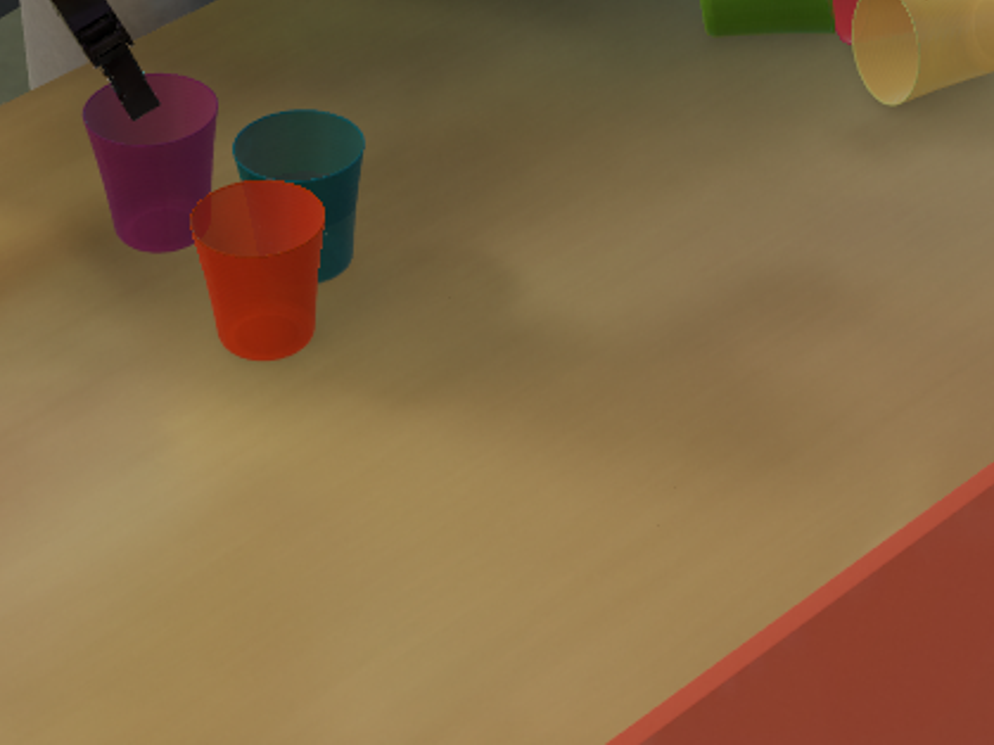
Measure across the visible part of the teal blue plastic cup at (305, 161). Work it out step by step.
Actual span ≈ 8.2 cm
Opposite edges: (270, 114), (355, 228)
Span in the image = sqrt((355 - 270)^2 + (228 - 114)^2) = 142 px
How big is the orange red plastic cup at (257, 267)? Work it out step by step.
Actual span ≈ 10.0 cm
Opposite edges: (257, 180), (257, 360)
Span in the image = 360 - 180 = 180 px
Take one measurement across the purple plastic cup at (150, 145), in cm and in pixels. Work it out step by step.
Actual span ≈ 10.1 cm
Opposite edges: (150, 74), (150, 253)
Span in the image = 253 - 74 = 179 px
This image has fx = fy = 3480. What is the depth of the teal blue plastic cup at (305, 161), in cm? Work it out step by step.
Depth = focal length * actual span / span in the image = 3480 * 8.2 / 142 = 201.0 cm
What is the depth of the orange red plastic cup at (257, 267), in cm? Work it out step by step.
Depth = focal length * actual span / span in the image = 3480 * 10.0 / 180 = 193.3 cm
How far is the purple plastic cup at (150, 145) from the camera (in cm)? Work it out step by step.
Depth = focal length * actual span / span in the image = 3480 * 10.1 / 179 = 196.4 cm
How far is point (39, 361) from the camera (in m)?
1.925
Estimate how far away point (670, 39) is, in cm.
221.0
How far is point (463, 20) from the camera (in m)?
2.227
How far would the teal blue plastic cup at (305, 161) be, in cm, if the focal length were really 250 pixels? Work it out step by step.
Depth = focal length * actual span / span in the image = 250 * 8.2 / 142 = 14.4 cm
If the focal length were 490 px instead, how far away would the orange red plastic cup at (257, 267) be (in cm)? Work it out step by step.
Depth = focal length * actual span / span in the image = 490 * 10.0 / 180 = 27.2 cm
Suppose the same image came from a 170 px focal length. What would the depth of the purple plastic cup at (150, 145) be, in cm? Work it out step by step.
Depth = focal length * actual span / span in the image = 170 * 10.1 / 179 = 9.6 cm
